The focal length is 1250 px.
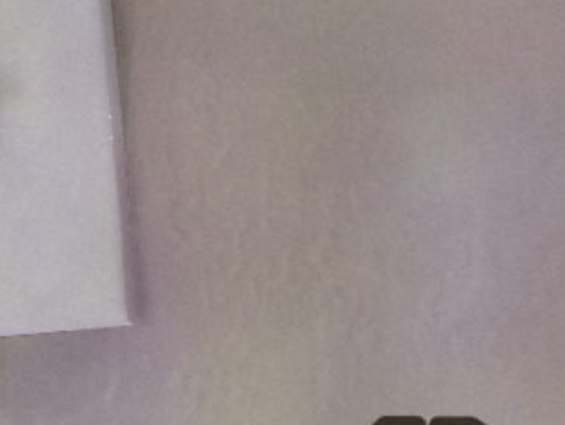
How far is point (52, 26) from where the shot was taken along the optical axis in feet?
1.055

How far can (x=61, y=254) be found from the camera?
338 millimetres

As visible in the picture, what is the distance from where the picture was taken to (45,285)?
0.340 meters

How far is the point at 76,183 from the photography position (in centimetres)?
33.4

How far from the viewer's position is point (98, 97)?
1.076 feet

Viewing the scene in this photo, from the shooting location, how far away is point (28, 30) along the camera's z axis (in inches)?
12.66
